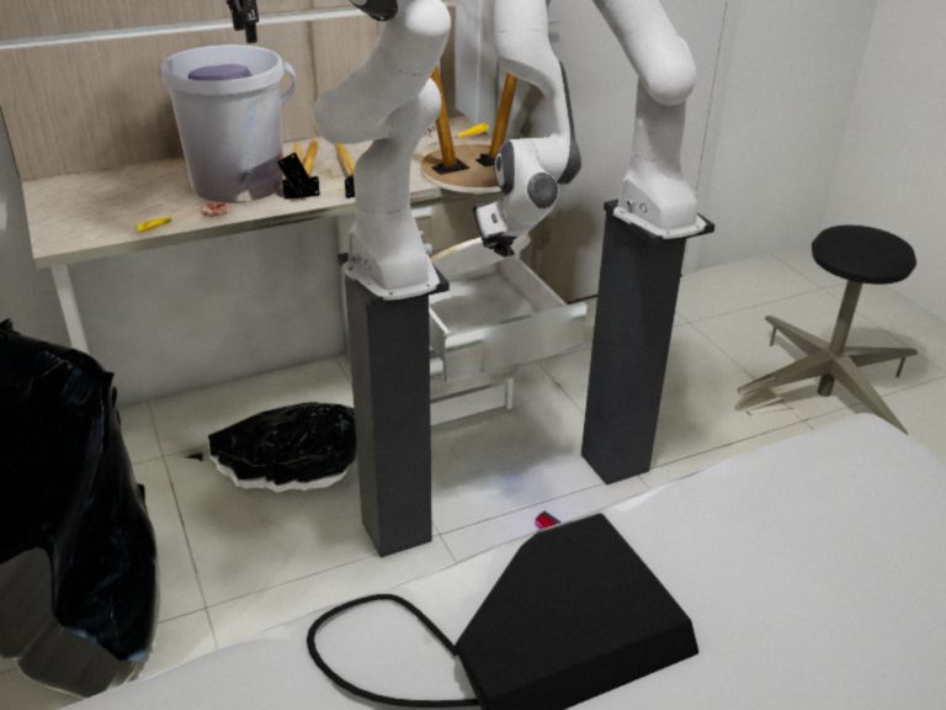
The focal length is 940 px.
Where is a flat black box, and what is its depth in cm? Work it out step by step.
Position in the image: (583, 646)
Opposite edges: (353, 693), (659, 580)
Size in pixels = √((659 − 353)² + (693 − 580)²) = 326 px
Real size ≈ 50.1 cm
Distance = focal length × real size / size in pixels = 940 × 50.1 / 326 = 144.5 cm
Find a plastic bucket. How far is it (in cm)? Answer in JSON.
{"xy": [223, 146], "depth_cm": 214.3}
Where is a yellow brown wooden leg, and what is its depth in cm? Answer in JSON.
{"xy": [501, 125], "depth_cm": 238.0}
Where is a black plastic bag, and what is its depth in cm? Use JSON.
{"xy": [313, 430], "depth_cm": 260.5}
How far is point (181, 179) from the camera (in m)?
2.35
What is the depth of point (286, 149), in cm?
251.2
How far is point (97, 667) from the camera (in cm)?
197.8
